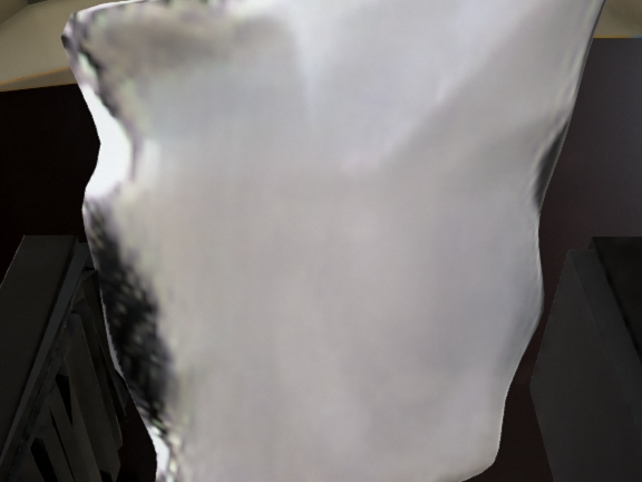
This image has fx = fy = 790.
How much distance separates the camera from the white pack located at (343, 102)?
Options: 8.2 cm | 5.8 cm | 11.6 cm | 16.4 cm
8.2 cm
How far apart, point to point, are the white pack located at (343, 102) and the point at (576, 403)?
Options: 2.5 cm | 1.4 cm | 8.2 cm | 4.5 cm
4.5 cm
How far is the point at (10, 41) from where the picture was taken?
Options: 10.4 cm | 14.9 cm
14.9 cm
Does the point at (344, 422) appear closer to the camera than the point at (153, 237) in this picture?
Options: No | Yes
No
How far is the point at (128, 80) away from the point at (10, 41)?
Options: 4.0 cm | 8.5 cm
8.5 cm
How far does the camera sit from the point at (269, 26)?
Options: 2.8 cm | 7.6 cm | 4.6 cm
7.6 cm
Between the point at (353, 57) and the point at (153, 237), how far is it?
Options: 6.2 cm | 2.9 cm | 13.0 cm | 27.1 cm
2.9 cm
